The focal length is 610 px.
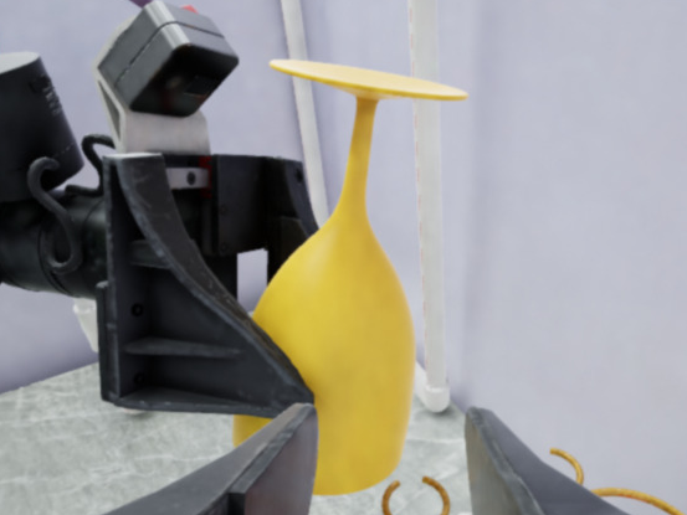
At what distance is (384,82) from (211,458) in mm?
638

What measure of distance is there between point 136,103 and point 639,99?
334 millimetres

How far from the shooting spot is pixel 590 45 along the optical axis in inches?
17.71

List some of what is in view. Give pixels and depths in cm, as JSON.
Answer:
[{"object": "yellow wine glass", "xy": [350, 374], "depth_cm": 23.9}]

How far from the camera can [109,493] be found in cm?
73.8

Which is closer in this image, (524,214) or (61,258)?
(61,258)

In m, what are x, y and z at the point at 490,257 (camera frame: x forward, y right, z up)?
(0.655, 0.159, 0.000)

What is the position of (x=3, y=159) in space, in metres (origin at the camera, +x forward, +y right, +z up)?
(0.293, -0.155, 0.044)

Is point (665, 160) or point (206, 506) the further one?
point (665, 160)

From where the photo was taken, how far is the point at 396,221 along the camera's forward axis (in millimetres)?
853

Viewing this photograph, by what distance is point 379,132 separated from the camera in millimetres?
830

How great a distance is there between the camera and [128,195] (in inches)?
9.17

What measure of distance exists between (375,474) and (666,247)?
0.964ft

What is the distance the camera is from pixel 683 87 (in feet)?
1.261

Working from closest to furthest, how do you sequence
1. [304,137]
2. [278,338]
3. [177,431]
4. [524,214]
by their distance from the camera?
1. [278,338]
2. [524,214]
3. [177,431]
4. [304,137]

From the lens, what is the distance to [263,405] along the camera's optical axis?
241 millimetres

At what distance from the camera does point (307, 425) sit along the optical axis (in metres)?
0.131

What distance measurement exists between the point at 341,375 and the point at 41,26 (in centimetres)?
74.2
